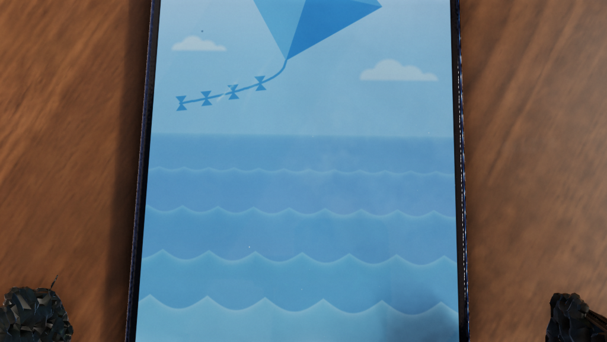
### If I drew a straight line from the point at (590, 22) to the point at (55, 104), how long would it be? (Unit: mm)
around 139 millimetres

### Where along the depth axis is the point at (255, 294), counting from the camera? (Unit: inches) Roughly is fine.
around 5 inches

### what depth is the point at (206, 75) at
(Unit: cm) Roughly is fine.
around 13 centimetres

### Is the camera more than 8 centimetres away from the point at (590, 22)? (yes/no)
yes

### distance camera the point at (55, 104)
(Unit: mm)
around 133 millimetres

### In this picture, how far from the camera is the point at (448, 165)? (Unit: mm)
around 120 millimetres

